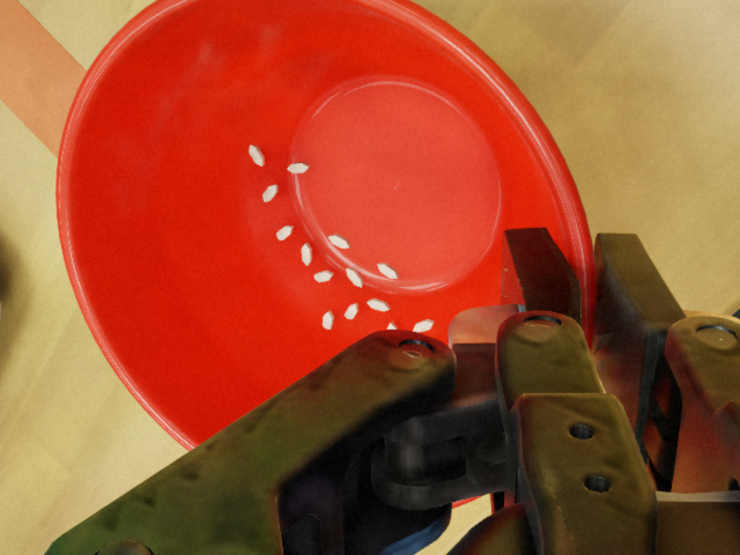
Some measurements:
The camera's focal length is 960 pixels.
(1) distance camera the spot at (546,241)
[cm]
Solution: 16.4 centimeters
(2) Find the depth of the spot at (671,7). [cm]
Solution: 21.5 centimeters
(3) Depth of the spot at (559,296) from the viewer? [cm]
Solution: 14.5 centimeters
